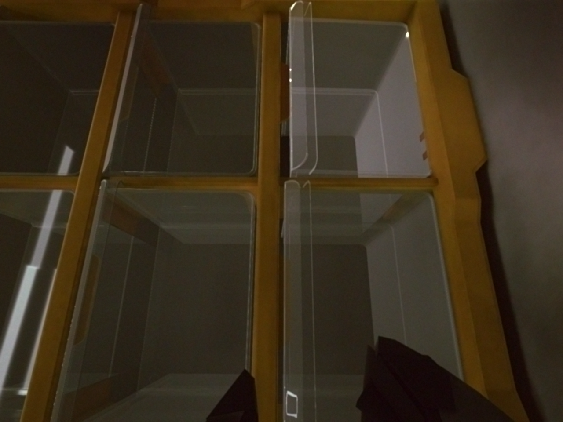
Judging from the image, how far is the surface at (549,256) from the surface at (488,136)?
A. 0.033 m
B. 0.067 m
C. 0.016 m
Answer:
B
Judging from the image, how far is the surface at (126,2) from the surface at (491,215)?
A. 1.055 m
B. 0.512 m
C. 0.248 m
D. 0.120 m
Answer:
C
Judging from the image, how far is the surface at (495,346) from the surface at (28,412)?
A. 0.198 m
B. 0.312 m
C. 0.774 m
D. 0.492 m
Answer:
A
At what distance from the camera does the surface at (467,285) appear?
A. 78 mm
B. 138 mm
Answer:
B
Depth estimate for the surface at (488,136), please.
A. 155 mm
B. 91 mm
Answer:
A
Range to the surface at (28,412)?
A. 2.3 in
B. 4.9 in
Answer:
B
